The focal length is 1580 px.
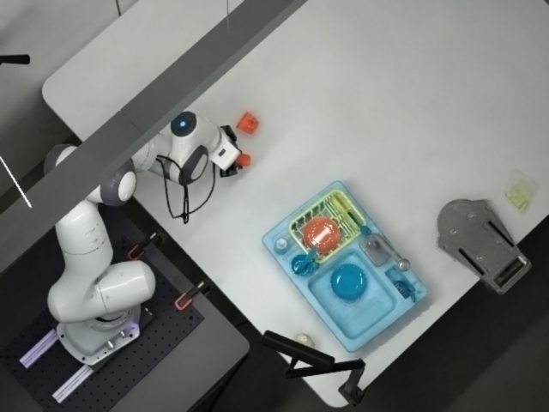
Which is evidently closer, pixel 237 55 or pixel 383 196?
pixel 237 55

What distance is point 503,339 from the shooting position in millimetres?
4884

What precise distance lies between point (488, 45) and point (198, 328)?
1.137 meters

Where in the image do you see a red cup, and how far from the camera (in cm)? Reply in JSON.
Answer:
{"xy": [245, 126], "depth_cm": 427.9}

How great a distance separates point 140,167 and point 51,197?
1.180 m

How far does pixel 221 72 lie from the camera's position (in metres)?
2.565

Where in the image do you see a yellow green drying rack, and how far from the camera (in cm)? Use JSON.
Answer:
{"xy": [346, 207], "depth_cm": 422.2}

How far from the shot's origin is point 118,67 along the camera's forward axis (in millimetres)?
4356

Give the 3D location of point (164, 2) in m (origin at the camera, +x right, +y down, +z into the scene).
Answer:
(-0.307, -0.567, 4.398)

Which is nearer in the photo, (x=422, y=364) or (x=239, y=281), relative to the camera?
(x=239, y=281)

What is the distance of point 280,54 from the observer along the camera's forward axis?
172.23 inches

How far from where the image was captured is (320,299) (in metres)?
4.194

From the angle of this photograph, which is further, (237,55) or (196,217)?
(196,217)

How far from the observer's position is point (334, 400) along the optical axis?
4.179 metres

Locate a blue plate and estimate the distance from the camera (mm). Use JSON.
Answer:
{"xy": [345, 275], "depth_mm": 4206}

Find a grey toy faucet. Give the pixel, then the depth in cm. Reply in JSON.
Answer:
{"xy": [374, 253], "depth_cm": 414.8}

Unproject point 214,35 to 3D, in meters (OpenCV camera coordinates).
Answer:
(-0.097, -0.273, 2.536)

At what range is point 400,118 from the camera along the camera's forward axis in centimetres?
434.5

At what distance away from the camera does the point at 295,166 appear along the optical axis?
430.9cm

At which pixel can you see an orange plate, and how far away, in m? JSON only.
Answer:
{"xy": [318, 235], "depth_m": 4.220}

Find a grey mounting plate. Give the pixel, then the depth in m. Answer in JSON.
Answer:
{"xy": [471, 229], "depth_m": 4.263}

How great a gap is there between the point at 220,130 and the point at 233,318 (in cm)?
107.3

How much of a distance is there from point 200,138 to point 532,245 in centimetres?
150.3
